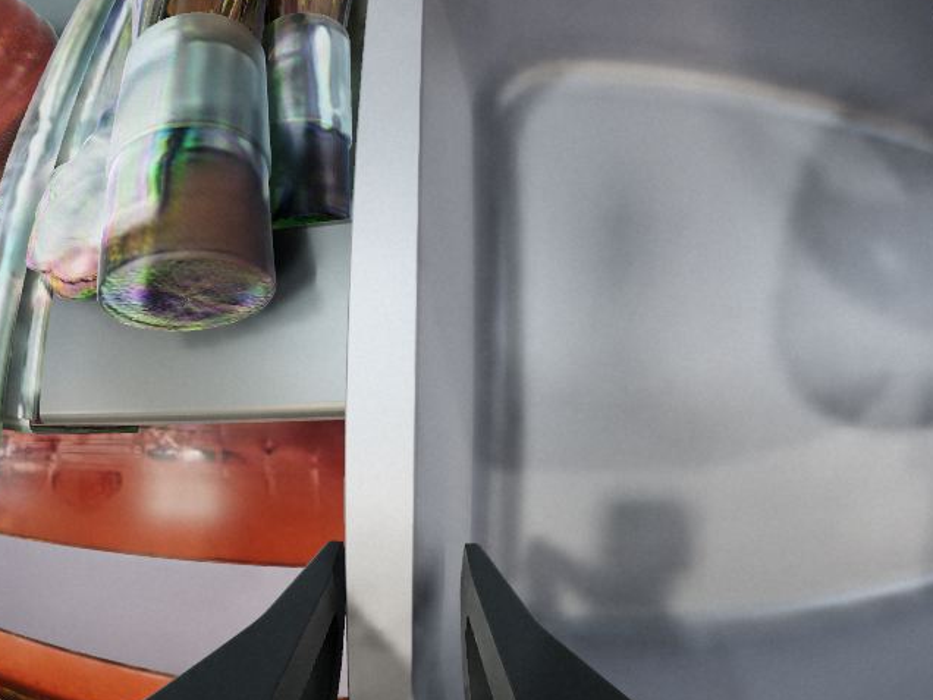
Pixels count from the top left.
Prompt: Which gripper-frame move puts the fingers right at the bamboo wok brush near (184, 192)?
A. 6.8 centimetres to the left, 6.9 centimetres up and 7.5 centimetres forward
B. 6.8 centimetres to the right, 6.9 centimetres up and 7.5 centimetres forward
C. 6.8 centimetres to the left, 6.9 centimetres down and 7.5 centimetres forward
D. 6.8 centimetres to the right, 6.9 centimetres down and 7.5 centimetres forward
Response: A. 6.8 centimetres to the left, 6.9 centimetres up and 7.5 centimetres forward

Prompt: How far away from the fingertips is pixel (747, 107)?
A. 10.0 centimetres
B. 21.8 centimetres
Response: B. 21.8 centimetres

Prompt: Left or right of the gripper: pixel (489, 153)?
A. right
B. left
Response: A. right

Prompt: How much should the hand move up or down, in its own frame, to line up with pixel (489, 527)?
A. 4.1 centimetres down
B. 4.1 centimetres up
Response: A. 4.1 centimetres down

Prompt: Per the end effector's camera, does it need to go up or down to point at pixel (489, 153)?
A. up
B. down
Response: A. up

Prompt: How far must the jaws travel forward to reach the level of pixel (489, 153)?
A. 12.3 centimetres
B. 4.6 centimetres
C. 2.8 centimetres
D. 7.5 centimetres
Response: A. 12.3 centimetres

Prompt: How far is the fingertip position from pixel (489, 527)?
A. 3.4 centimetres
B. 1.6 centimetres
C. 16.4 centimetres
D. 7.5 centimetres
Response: D. 7.5 centimetres

